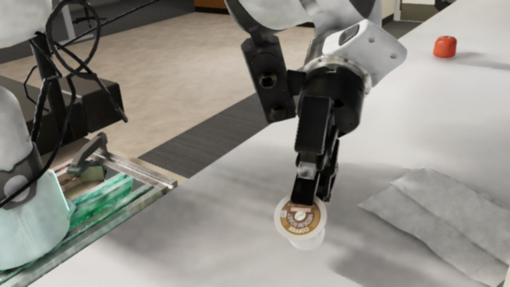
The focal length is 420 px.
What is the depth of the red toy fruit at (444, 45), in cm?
104.1
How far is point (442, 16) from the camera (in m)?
1.48
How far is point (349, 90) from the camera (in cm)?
47.2
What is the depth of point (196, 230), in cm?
50.6
